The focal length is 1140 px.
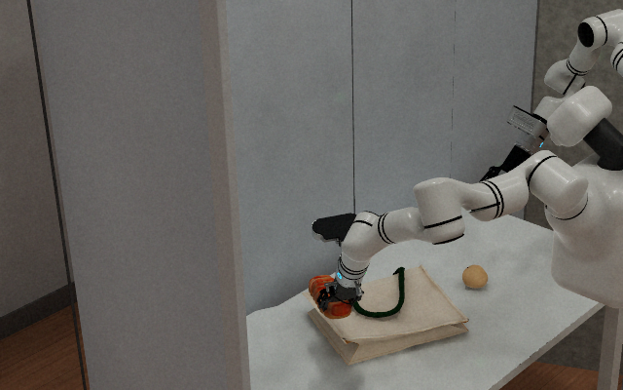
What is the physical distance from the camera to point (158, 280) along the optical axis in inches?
82.96

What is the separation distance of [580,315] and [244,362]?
994 mm

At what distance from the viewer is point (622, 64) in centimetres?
244.5

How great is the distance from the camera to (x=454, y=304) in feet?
8.657

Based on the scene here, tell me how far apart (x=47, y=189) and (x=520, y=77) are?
1.678 m

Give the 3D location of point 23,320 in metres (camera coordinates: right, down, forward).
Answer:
(-1.012, 0.440, 4.022)

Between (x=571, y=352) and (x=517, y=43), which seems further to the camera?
(x=571, y=352)

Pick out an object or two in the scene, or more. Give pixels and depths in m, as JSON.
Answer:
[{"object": "round tan food", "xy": [479, 276], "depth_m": 2.764}, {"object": "cream handbag", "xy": [398, 306], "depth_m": 2.624}]

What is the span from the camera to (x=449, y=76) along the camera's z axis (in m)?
3.051

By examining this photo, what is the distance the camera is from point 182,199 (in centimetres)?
197.3

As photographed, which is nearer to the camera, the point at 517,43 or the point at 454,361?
the point at 454,361

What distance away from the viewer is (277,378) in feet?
8.168

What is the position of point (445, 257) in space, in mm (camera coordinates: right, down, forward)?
(343, 161, 2930)

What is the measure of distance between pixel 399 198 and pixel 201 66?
1.315 m

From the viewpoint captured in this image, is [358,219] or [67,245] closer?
[358,219]

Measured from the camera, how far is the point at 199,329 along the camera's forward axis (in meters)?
2.085

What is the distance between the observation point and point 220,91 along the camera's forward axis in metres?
1.786

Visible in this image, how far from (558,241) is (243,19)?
79.9 cm
